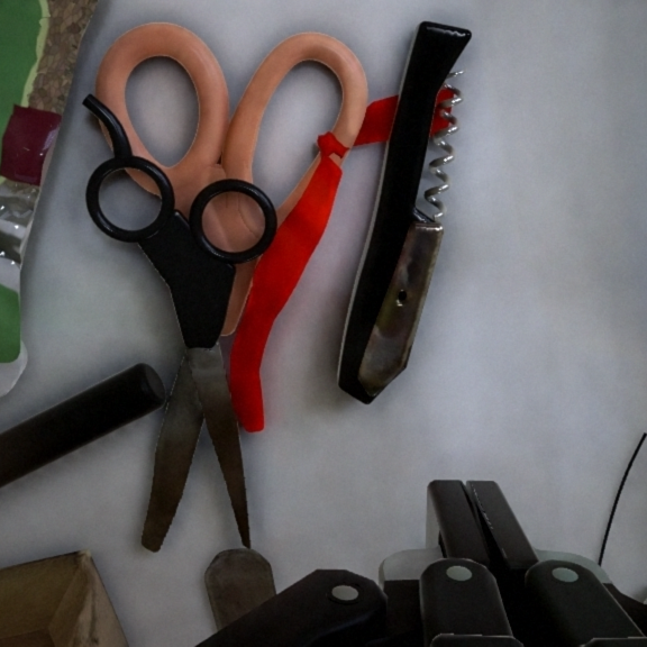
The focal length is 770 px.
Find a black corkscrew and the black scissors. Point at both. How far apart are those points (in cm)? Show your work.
Black corkscrew: at (417, 244), depth ≈ 25.5 cm
Black scissors: at (170, 243), depth ≈ 25.5 cm
Offset in the image plane ≈ 8.2 cm
Depth offset = 25.5 - 25.5 = 0.0 cm
Total distance = sqrt(offset in the image plane^2 + depth offset^2) = sqrt(8.2^2 + 0.0^2) = 8.2 cm
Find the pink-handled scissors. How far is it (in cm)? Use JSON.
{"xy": [356, 121], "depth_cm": 25.0}
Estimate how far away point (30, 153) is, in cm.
23.0
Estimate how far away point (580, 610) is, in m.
0.111
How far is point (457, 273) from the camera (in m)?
0.275
